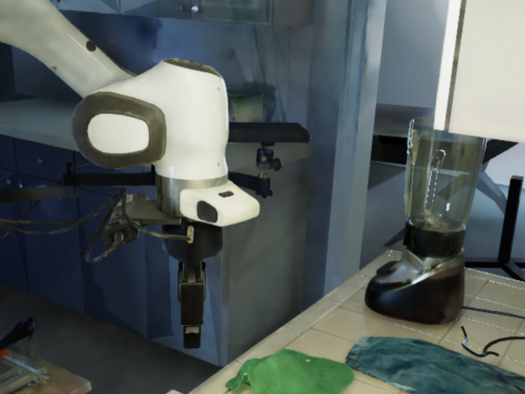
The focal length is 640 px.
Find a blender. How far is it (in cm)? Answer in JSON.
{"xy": [421, 278], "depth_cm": 121.0}
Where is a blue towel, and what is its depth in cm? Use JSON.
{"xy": [402, 362], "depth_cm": 107.2}
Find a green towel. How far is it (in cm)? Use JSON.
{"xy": [319, 385], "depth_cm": 99.9}
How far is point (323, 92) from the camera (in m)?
2.65
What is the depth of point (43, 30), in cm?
78.5
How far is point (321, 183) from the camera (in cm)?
278.1
